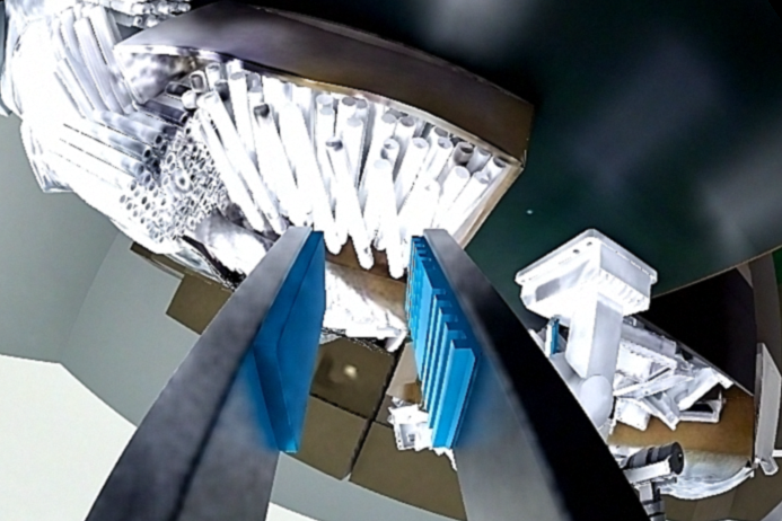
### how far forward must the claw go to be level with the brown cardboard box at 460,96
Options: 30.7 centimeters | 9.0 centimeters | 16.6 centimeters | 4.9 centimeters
9.0 centimeters

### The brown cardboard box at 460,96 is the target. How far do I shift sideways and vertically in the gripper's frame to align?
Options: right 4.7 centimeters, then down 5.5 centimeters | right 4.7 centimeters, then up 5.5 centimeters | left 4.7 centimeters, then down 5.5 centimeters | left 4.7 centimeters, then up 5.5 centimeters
right 4.7 centimeters, then up 5.5 centimeters

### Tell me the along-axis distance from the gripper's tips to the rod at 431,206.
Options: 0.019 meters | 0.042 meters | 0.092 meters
0.092 meters

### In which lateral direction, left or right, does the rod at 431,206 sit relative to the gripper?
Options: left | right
right

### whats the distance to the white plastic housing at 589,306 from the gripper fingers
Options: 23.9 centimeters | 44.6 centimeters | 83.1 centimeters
23.9 centimeters

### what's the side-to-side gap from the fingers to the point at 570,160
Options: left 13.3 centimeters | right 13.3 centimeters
right 13.3 centimeters

